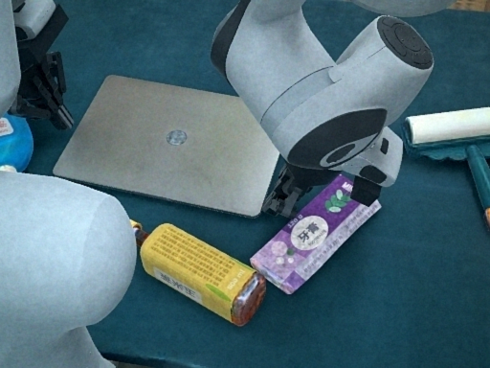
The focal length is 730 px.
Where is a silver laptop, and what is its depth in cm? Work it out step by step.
Pixel: (164, 163)
Edge pixels: (79, 123), (276, 164)
Span in pixels = √((276 - 79)² + (164 - 123)²) = 201 px
Real span ≈ 30.3 cm
Depth = focal length · real span / span in pixels = 730 · 30.3 / 201 = 110.0 cm
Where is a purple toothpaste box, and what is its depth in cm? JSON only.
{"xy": [342, 220], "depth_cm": 94.7}
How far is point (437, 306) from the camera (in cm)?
89.0
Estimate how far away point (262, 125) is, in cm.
71.1
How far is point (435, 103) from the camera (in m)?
1.11
